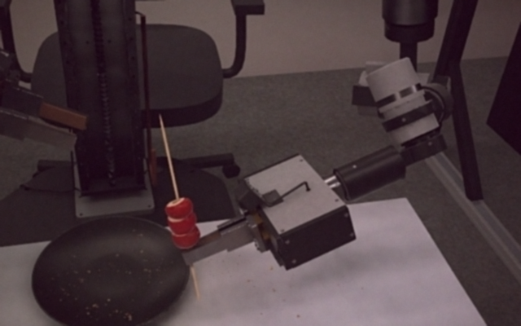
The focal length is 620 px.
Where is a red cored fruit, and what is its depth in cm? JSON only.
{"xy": [175, 213], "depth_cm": 65.2}
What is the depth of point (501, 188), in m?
2.085
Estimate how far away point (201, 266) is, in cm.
89.5
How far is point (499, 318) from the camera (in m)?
1.647
